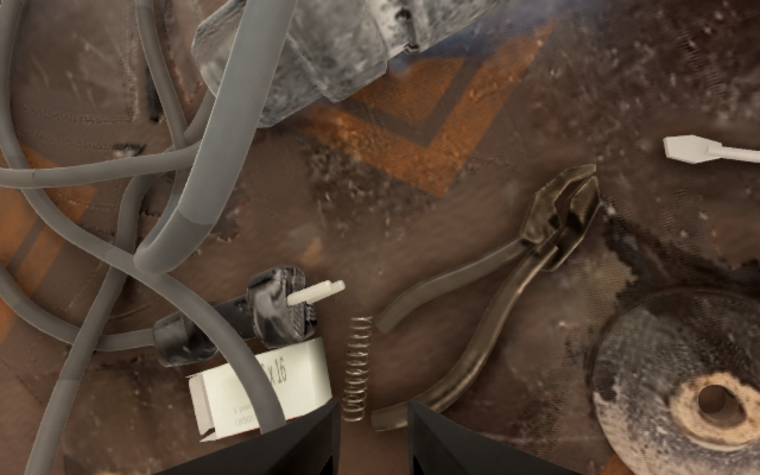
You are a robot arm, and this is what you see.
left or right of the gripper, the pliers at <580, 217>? right
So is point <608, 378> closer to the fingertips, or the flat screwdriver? point <608, 378>
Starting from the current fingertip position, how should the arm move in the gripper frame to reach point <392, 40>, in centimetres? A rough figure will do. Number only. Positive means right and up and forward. +1, +13, +4
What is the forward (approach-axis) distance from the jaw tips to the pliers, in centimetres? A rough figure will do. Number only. 4
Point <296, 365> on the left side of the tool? Yep
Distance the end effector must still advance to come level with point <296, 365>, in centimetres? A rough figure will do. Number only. 4
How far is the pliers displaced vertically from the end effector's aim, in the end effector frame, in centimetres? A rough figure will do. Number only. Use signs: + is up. +6
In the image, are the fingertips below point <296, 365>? Yep
